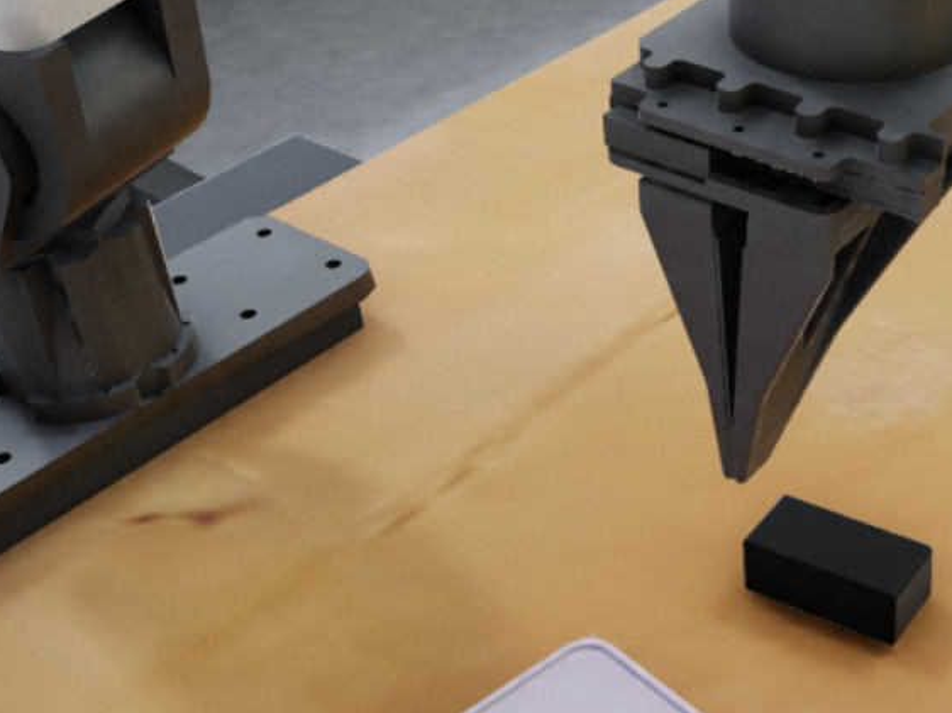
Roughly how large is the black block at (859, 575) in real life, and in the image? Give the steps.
True size: about 5.4 cm
Endpoints: (750, 533), (924, 601)
Size in pixels = sqrt((924 - 750)^2 + (601 - 533)^2) = 187 px
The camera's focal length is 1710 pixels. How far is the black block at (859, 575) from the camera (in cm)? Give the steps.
Depth = focal length * true size / size in pixels = 1710 * 5.4 / 187 = 49.4 cm
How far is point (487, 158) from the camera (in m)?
0.745
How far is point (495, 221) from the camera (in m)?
0.701
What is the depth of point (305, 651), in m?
0.504
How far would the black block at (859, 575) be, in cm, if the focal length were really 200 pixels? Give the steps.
Depth = focal length * true size / size in pixels = 200 * 5.4 / 187 = 5.8 cm
